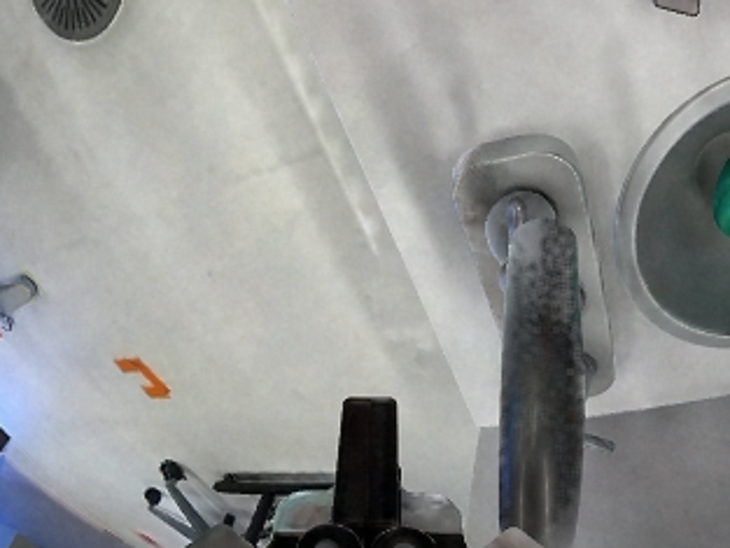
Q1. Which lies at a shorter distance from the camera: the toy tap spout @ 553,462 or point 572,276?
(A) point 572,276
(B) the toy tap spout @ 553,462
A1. (B)

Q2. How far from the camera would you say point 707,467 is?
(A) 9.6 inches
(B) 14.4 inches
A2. (A)

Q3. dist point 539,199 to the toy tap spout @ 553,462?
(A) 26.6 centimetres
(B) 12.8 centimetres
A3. (B)

